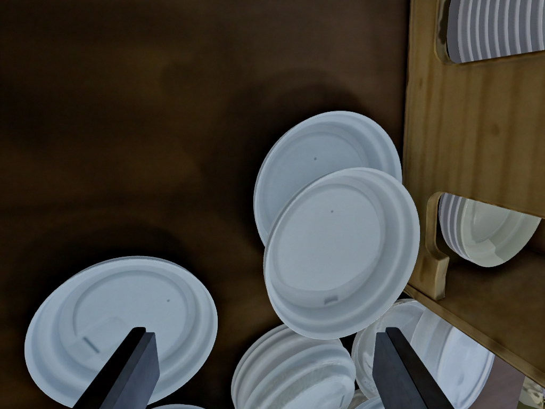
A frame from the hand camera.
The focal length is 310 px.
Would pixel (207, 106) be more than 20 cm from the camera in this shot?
no
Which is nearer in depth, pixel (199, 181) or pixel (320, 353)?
pixel (199, 181)
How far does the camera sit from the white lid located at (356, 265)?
18 cm
